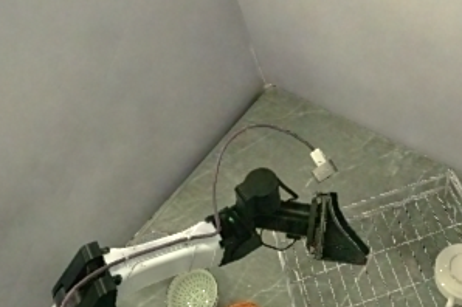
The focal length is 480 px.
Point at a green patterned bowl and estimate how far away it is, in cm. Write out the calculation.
Location: (202, 295)
Opposite edges: (165, 296), (218, 296)
Span in the image = 218 − 165 = 53 px
True span ≈ 11.2 cm
Distance = focal length × true span ÷ span in the image = 480 × 11.2 ÷ 53 = 101.4 cm
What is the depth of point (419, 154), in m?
1.19
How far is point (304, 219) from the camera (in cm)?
80.5
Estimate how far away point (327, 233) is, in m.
0.78
